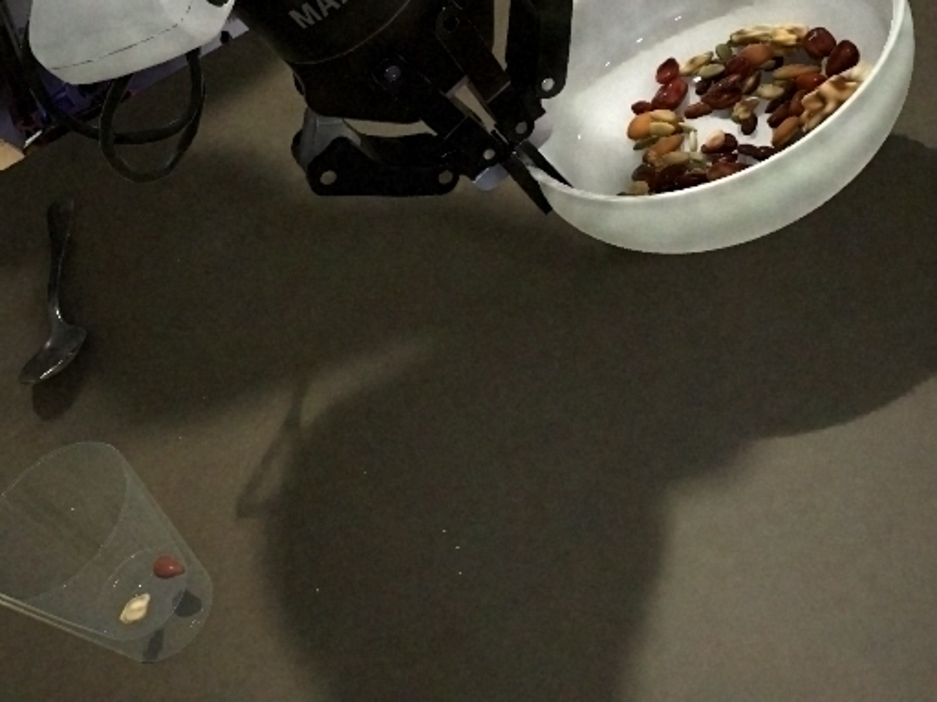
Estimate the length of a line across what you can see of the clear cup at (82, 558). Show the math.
True size ≈ 10.0 cm
Edges: (21, 473), (156, 661)
Size in the image = √((156 − 21)² + (661 − 473)²) = 231 px
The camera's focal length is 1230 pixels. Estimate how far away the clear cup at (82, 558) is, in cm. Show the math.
Depth = focal length × true size / size in the image = 1230 × 10.0 / 231 = 53.2 cm
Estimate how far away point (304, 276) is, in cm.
66.7
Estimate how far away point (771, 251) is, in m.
0.54
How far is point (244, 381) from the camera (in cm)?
63.4
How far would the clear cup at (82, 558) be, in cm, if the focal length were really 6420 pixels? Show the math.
Depth = focal length × true size / size in the image = 6420 × 10.0 / 231 = 277.9 cm
